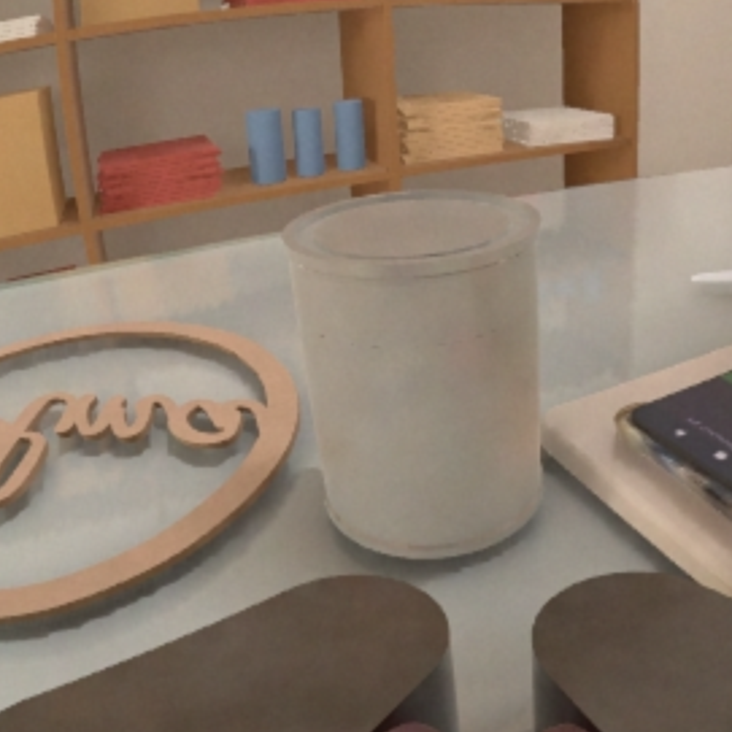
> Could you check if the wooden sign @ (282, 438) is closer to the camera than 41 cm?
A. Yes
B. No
A.
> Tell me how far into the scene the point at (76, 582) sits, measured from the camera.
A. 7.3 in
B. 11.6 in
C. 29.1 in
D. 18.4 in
A.
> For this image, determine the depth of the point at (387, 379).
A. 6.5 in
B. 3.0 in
A.
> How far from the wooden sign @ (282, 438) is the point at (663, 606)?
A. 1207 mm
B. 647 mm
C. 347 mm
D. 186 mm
D.
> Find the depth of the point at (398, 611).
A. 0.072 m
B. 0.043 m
A.
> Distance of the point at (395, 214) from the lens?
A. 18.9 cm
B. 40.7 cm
A.
